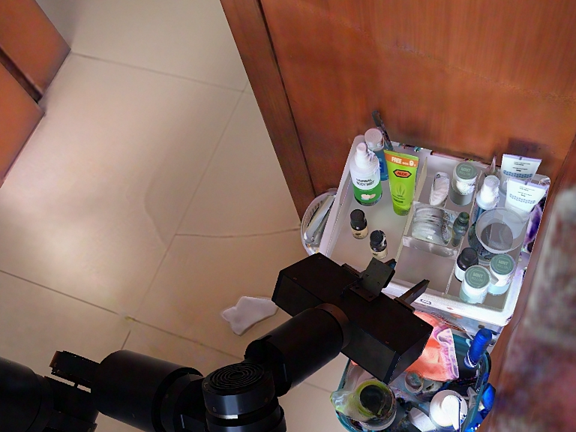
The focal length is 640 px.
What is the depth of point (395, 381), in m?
0.978
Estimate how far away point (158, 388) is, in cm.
61.2
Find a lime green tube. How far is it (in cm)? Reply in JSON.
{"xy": [402, 171], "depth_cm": 82.5}
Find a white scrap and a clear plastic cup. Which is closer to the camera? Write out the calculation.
White scrap: pixel (247, 308), depth ≈ 129.4 cm
Clear plastic cup: pixel (511, 227), depth ≈ 80.6 cm
Compare the depths: 80.6 < 129.4
Closer: clear plastic cup
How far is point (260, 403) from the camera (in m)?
0.542
